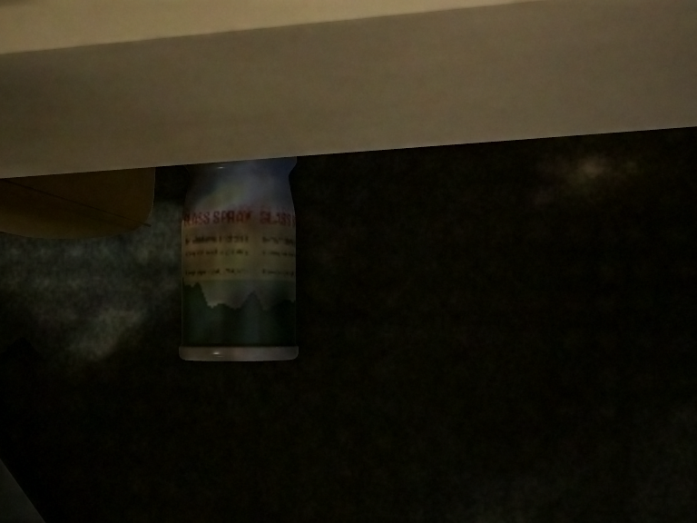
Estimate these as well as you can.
If I drew a straight line from pixel (39, 197) to the spray bottle at (220, 265), how long would it be (inches)?
7.3 inches

In terms of distance to the camera, which is greater: pixel (657, 103) or pixel (465, 373)?
pixel (465, 373)

camera to the spray bottle at (220, 265) distance pls
(in inches)
28.7 inches

Is pixel (491, 358) at less than 13 inches from the camera? True or false?
false

Work out how far pixel (205, 420) is from the camera's viewpoint. (in inches)
31.8 inches

From the camera's viewpoint, is pixel (285, 353) closer in than pixel (39, 197)? True or false?
false

Depth to pixel (225, 458), please. (in inches)
31.6 inches

